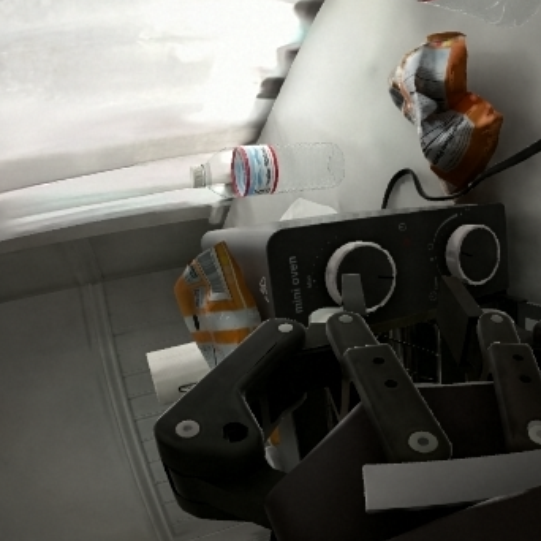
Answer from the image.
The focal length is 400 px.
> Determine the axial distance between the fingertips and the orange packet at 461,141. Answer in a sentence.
In the gripper's forward direction, the gap from the tips to the orange packet at 461,141 measures 142 mm.
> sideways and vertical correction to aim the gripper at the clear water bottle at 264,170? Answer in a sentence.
The gripper is lined up with the clear water bottle at 264,170 once it moves 102 mm to the left and 9 mm up.
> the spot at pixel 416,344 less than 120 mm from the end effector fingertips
No.
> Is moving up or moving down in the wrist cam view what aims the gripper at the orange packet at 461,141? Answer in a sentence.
In the wrist camera image, pointing straight at the orange packet at 461,141 requires the gripper to move up.
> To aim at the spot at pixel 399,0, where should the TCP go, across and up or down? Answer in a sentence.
The end effector points straight at the spot at pixel 399,0 after shifting 47 mm to the right and 203 mm up.
